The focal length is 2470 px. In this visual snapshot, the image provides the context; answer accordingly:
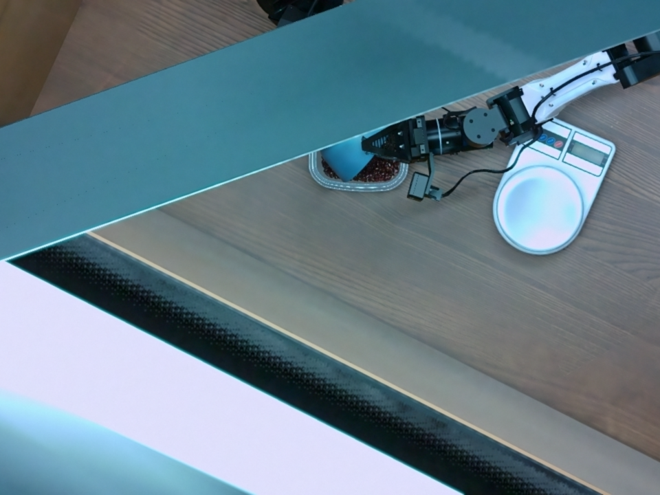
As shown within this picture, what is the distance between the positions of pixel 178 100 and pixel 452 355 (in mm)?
2012

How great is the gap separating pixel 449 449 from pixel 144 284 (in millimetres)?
513

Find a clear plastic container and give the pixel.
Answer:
(359, 186)

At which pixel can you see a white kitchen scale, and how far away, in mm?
[544, 221], 4078 mm

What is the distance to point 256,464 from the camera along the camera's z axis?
2.492m

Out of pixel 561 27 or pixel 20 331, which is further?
pixel 20 331

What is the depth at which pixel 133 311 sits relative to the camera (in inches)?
122.70

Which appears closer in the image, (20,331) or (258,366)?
(20,331)

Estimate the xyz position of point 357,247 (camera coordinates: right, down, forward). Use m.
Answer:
(0.046, 0.001, 4.148)

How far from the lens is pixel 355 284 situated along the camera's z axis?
4.149m

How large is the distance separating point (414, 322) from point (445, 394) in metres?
0.771

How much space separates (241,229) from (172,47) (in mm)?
331

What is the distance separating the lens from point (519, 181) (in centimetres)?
408.2

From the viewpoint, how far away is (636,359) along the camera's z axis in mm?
4102

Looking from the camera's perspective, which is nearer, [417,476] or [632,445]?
[417,476]

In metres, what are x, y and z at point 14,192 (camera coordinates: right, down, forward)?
(-0.279, -0.048, 2.188)

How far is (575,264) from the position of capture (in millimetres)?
4112

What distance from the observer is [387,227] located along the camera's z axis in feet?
13.593

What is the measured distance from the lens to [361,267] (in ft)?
13.607
